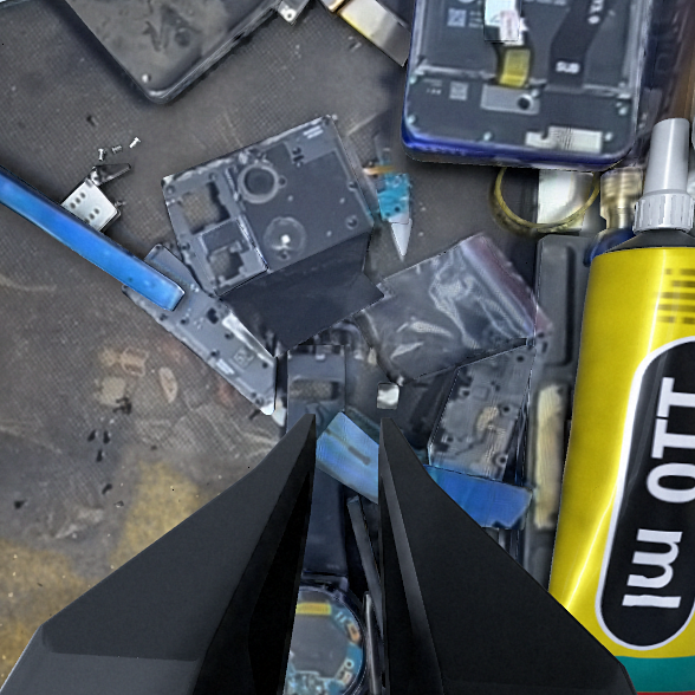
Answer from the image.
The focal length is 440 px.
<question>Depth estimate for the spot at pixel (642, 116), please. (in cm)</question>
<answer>14.6 cm from the camera.</answer>
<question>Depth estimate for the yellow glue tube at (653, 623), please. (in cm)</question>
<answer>12.7 cm from the camera.</answer>
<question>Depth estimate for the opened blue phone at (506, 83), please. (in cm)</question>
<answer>13.3 cm from the camera.</answer>
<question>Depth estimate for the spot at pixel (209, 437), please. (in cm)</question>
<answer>15.9 cm from the camera.</answer>
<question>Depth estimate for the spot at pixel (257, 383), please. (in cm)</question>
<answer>15.4 cm from the camera.</answer>
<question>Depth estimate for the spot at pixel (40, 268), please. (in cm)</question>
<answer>16.1 cm from the camera.</answer>
